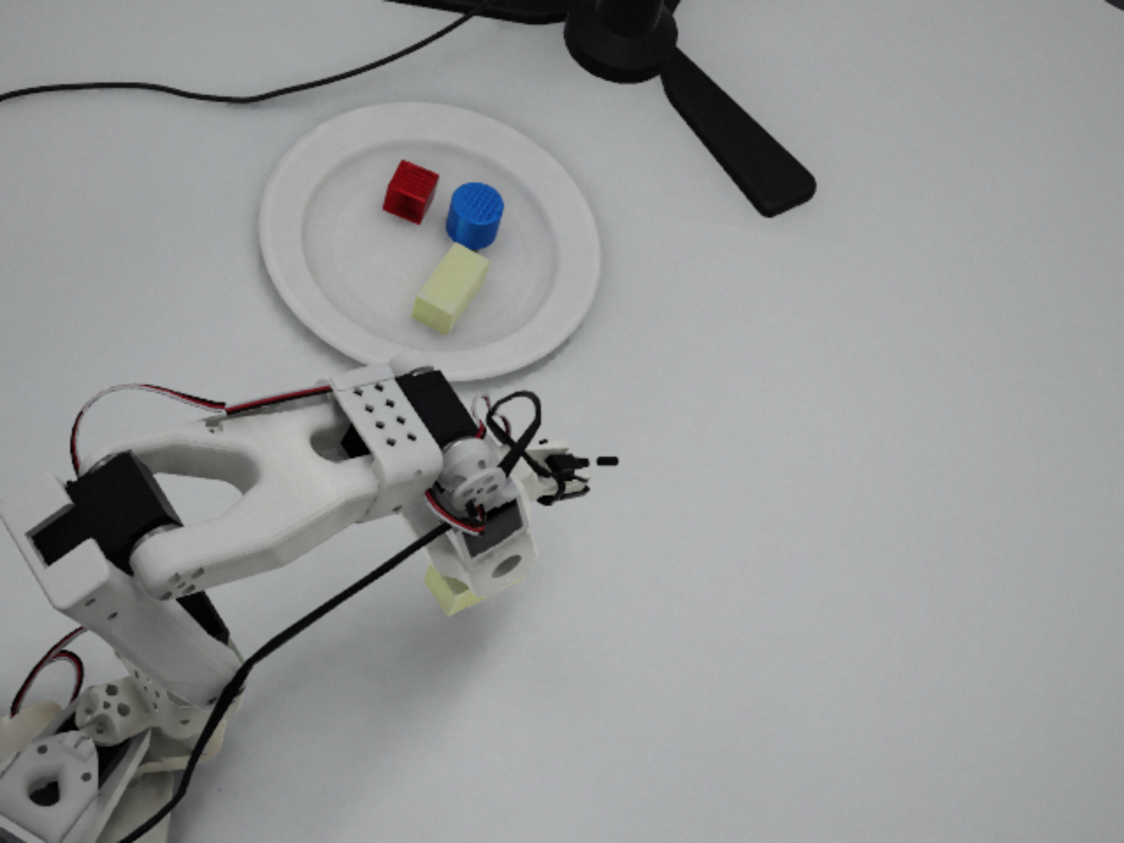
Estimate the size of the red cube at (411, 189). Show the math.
True span: about 2.8 cm
Edge pixels: (399, 217), (421, 166)
Span in pixels = sqrt((421 - 399)^2 + (217 - 166)^2) = 56 px
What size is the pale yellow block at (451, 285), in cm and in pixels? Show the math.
True span: about 4.4 cm
Edge pixels: (424, 324), (475, 253)
Span in pixels = sqrt((475 - 424)^2 + (324 - 253)^2) = 87 px
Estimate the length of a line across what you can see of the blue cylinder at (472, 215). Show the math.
True span: about 2.6 cm
Edge pixels: (449, 209), (500, 222)
Span in pixels = sqrt((500 - 449)^2 + (222 - 209)^2) = 53 px
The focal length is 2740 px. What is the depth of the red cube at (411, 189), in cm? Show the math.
Depth = focal length * true span / span in pixels = 2740 * 2.8 / 56 = 137.0 cm
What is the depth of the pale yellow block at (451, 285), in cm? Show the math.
Depth = focal length * true span / span in pixels = 2740 * 4.4 / 87 = 138.6 cm
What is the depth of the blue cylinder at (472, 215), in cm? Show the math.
Depth = focal length * true span / span in pixels = 2740 * 2.6 / 53 = 134.4 cm
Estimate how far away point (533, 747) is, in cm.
122.1
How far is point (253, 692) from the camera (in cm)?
120.9
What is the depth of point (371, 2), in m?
1.442
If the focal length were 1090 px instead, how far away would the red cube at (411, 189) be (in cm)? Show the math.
Depth = focal length * true span / span in pixels = 1090 * 2.8 / 56 = 54.5 cm
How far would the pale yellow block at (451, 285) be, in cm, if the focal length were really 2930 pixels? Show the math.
Depth = focal length * true span / span in pixels = 2930 * 4.4 / 87 = 148.2 cm
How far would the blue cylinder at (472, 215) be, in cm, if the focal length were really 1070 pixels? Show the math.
Depth = focal length * true span / span in pixels = 1070 * 2.6 / 53 = 52.5 cm
